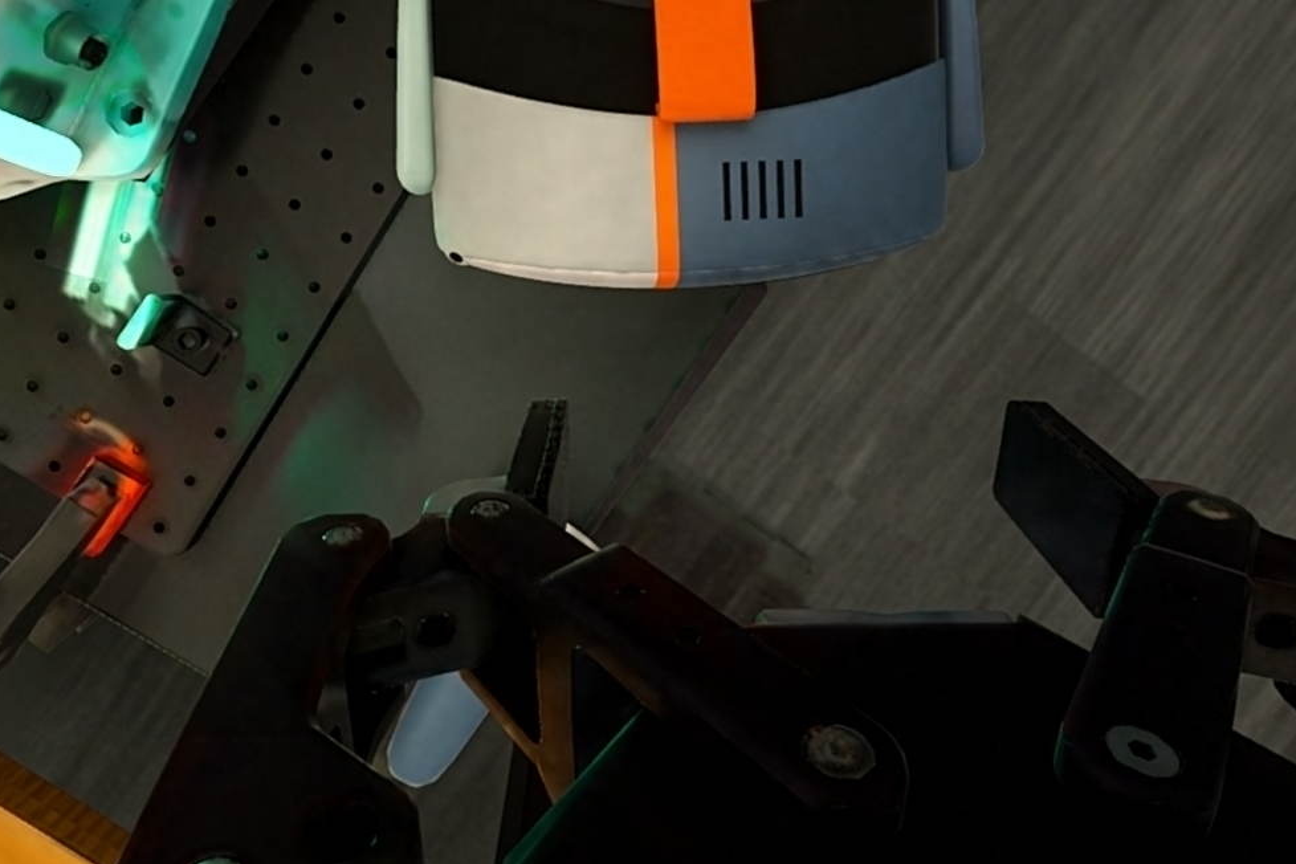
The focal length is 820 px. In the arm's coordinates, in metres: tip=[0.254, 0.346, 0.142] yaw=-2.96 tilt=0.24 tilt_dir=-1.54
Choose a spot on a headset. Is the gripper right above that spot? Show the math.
Headset: pixel (778, 118)
Where the gripper would land: (674, 327)
Offset right in the image: about 0.014 m
Offset up in the image: about 0.071 m
Image right, in the arm's axes = (cos(yaw), sin(yaw)) = (cos(-2.96), sin(-2.96)) = (-0.984, -0.181)
Image up, in the arm's axes = (-sin(yaw), cos(yaw)) = (0.181, -0.984)
Move = offset right * image right + offset up * image up = 0.014 * (-0.984, -0.181) + 0.071 * (0.181, -0.984) = (-0.001, -0.072) m
Goal = tip + move = (0.254, 0.346) + (-0.001, -0.072) = (0.253, 0.274) m
Distance to move = sqrt((-0.001)^2 + (-0.072)^2) = 0.072 m
Lined up (within 0.02 m)? 0.072 >= 0.02, so no
